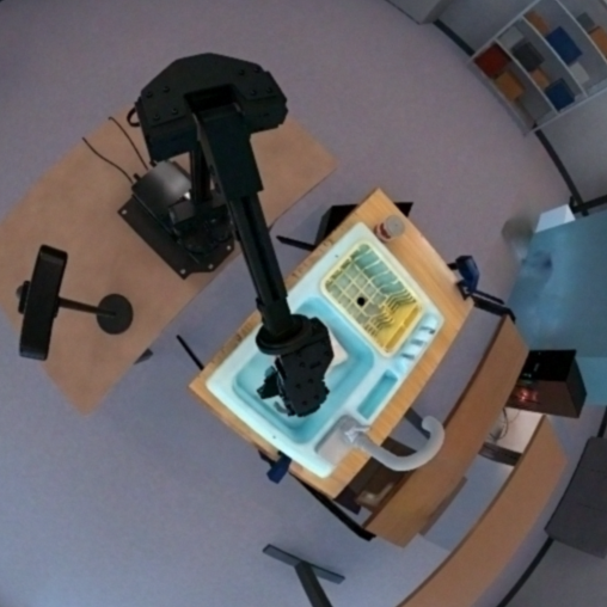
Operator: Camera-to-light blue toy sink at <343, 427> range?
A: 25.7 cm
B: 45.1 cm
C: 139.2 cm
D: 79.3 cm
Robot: B
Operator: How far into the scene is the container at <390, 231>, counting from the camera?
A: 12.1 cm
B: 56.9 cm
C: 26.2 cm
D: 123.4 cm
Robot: B
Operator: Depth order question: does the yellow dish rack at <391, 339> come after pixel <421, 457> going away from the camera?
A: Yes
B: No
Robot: A
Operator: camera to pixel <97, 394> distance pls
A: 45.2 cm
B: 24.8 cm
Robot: A
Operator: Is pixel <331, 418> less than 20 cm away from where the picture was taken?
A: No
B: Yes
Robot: A
